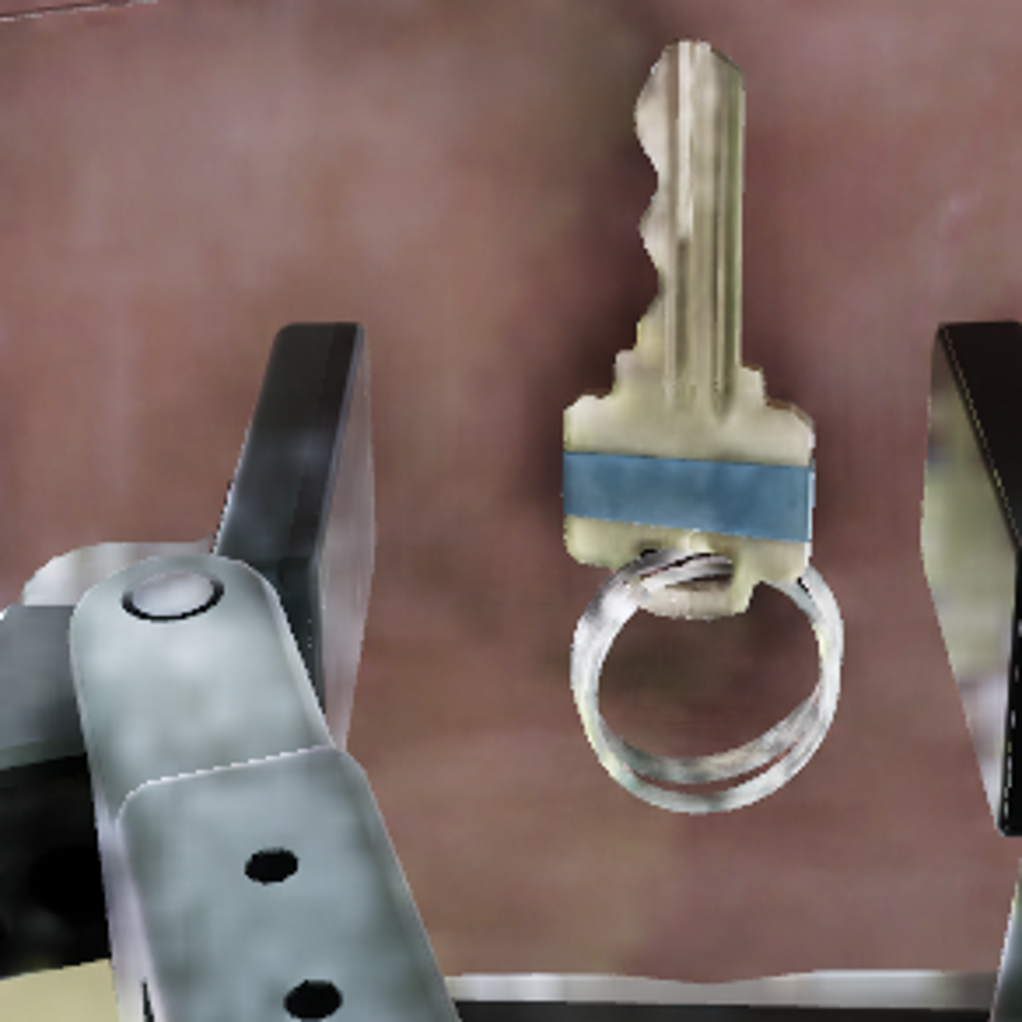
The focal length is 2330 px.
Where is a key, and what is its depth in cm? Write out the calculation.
Position in the image: (708, 456)
Opposite edges: (563, 430), (811, 420)
Size in the image = √((811 − 563)² + (430 − 420)²) = 248 px
True size ≈ 2.1 cm
Depth = focal length × true size ÷ size in the image = 2330 × 2.1 ÷ 248 = 19.7 cm
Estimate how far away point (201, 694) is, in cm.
12.5
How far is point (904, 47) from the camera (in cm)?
18.4
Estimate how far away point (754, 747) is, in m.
0.210
